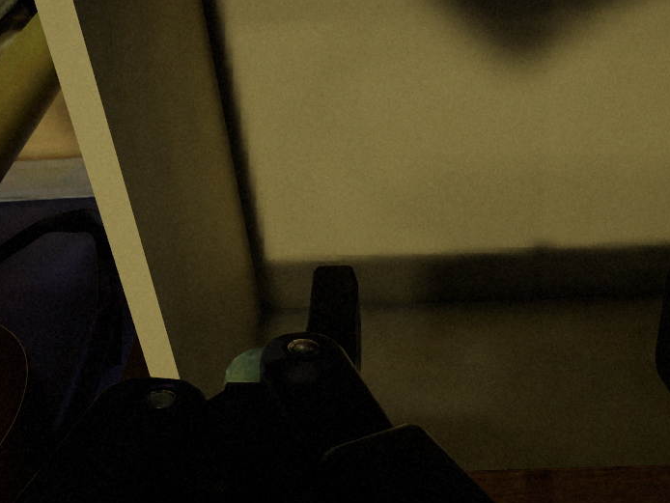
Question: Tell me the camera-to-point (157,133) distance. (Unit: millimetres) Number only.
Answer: 365

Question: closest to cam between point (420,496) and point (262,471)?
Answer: point (420,496)

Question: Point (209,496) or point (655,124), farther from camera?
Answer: point (655,124)

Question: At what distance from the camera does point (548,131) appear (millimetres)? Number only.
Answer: 490

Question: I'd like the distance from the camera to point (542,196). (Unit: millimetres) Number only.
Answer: 516

